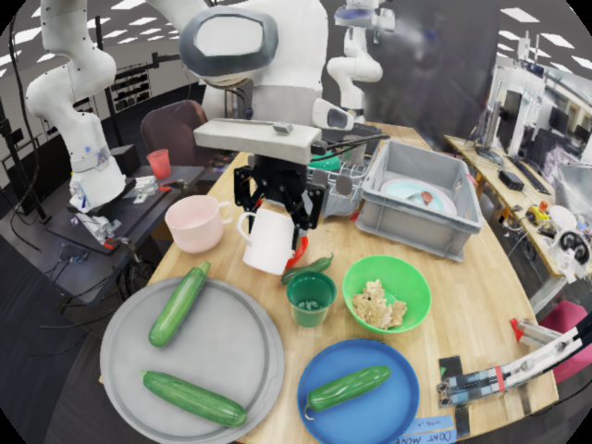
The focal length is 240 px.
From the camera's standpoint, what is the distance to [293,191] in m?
0.31

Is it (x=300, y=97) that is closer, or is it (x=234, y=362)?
(x=300, y=97)

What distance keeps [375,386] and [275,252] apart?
0.787ft

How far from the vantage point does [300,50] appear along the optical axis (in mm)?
215

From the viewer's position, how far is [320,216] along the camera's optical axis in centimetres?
31.6

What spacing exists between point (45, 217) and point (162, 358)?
2.341 ft

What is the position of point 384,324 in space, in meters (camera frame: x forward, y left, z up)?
(0.355, -0.146, -0.169)

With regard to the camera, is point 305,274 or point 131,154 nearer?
point 305,274

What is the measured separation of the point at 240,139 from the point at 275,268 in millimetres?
188

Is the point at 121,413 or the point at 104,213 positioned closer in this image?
the point at 121,413

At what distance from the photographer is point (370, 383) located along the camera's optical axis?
0.882 feet

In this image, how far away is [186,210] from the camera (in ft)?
1.81

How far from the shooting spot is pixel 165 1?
20.9 cm

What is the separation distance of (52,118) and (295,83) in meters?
0.58

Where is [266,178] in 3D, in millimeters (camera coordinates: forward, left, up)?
(319, 39, 58)

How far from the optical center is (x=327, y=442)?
0.743 feet

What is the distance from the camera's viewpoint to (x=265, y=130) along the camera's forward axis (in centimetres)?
21.7
